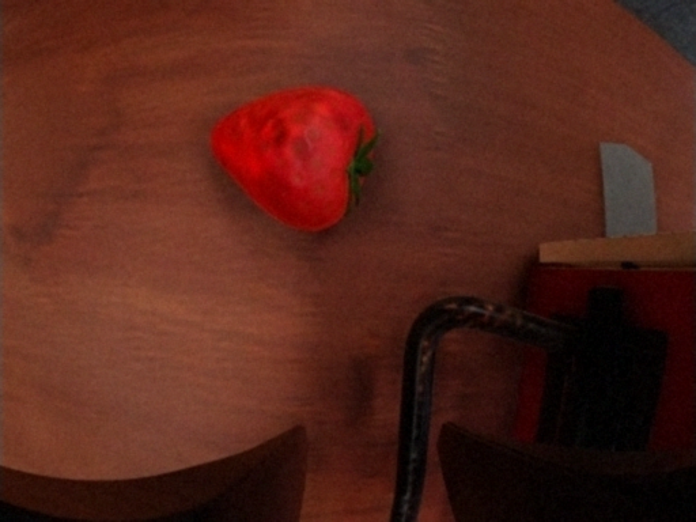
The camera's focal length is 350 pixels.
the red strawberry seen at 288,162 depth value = 2.8 inches.
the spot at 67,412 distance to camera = 3.8 inches.
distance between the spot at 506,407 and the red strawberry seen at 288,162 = 4.9 inches.
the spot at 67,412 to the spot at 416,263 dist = 5.8 inches.
